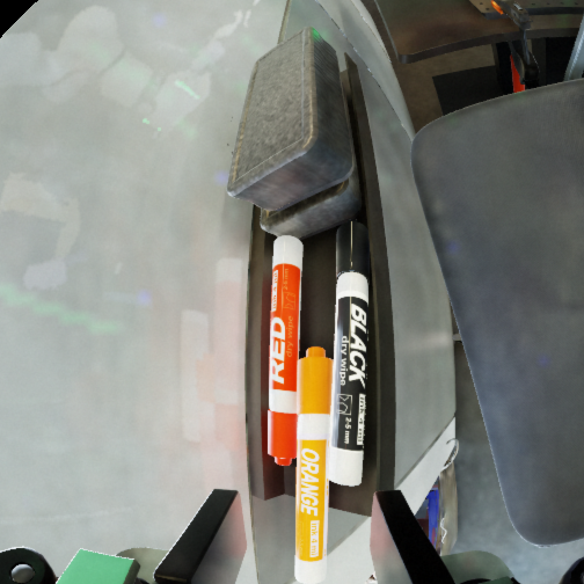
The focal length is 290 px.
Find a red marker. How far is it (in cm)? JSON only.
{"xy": [283, 389], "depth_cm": 13.8}
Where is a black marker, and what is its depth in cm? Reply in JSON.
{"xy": [353, 373], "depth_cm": 11.7}
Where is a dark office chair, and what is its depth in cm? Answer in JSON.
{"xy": [554, 377], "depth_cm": 18.5}
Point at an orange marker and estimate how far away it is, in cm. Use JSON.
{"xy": [308, 513], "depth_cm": 11.8}
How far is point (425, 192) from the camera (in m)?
0.289
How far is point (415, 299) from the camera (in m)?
0.494
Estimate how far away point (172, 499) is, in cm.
10.4
